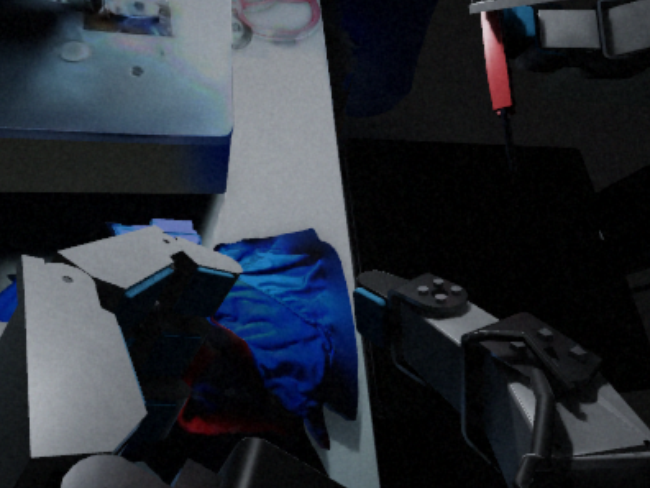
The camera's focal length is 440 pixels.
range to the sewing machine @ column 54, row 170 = 29 centimetres.
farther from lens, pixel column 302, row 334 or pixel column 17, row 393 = Pixel column 302, row 334.
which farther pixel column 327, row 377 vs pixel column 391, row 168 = Pixel column 391, row 168.
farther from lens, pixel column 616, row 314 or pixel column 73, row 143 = Pixel column 616, row 314.
